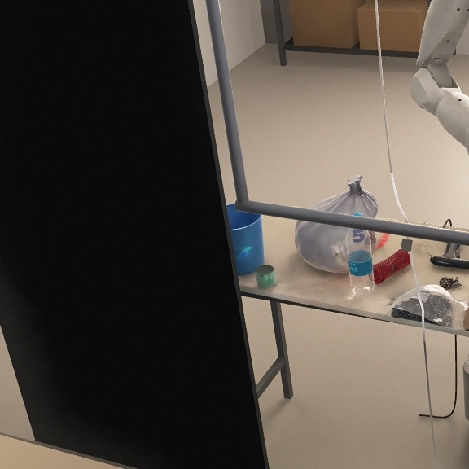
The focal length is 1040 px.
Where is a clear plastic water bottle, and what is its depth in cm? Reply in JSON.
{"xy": [359, 287], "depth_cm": 272.2}
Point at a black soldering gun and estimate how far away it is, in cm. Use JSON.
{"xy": [454, 259], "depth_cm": 279.8}
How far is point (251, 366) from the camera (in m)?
2.907
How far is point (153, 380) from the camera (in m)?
3.107
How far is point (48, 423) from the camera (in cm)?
346.0
